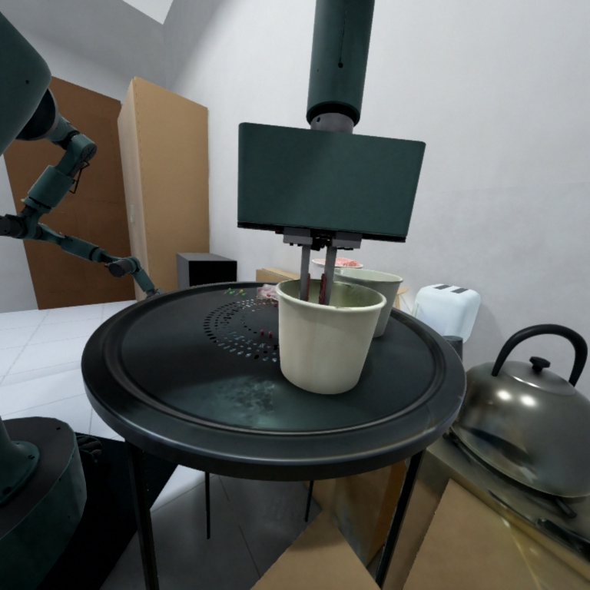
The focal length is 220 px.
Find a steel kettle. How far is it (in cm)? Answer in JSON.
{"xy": [555, 446], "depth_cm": 35.7}
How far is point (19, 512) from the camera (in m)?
0.498
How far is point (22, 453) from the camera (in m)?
0.590
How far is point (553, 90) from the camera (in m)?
0.495
